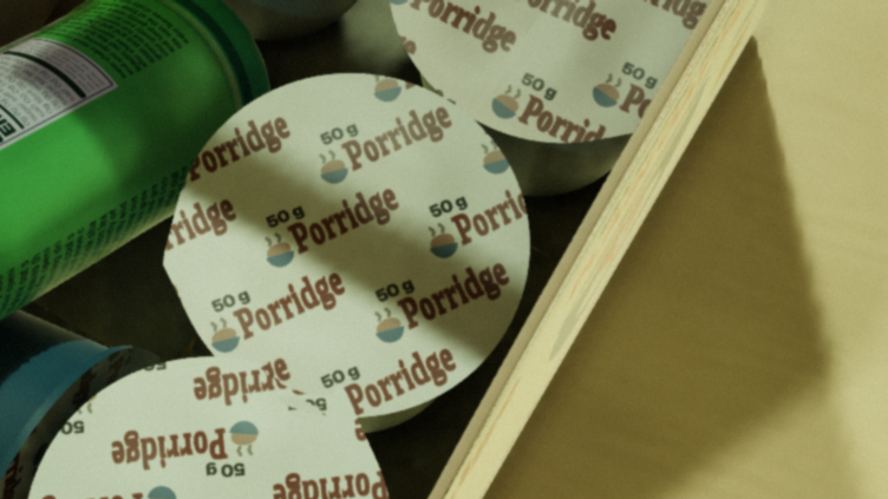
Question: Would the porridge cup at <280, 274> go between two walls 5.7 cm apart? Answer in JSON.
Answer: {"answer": false}

